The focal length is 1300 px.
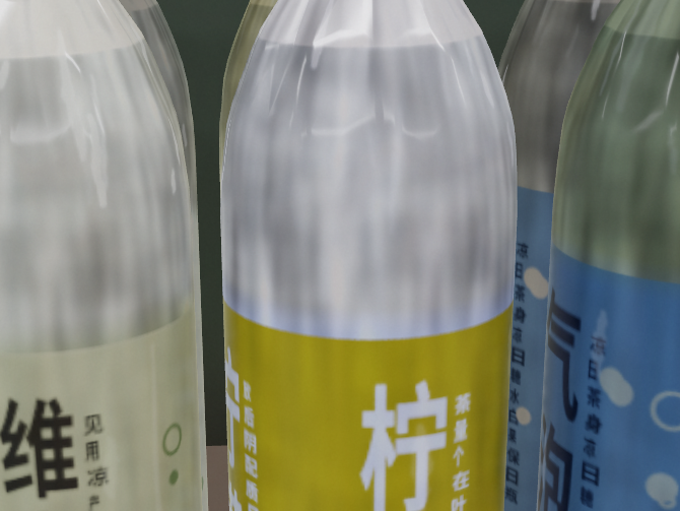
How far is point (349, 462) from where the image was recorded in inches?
10.21

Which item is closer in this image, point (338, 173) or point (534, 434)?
point (338, 173)

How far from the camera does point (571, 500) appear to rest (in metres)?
0.280

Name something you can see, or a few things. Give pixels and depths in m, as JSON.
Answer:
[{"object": "vitamin water bottle", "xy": [82, 438], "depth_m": 0.251}]

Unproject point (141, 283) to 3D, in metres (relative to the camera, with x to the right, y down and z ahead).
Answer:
(-0.038, 0.005, 0.251)

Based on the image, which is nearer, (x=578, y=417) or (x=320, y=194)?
(x=320, y=194)

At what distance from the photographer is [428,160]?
9.66 inches

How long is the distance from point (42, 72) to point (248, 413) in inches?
3.23

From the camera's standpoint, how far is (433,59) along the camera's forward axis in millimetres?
247

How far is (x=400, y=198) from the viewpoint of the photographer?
245 mm

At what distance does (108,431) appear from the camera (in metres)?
0.253

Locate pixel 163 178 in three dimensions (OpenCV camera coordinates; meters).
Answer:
(-0.034, -0.015, 0.253)

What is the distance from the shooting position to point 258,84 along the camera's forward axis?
0.836ft

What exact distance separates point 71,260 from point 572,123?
0.105m

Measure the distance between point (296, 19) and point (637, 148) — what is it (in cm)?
6.9

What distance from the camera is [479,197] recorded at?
0.829 feet

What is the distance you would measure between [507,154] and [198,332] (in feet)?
0.378

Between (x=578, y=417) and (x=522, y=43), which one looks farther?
(x=522, y=43)
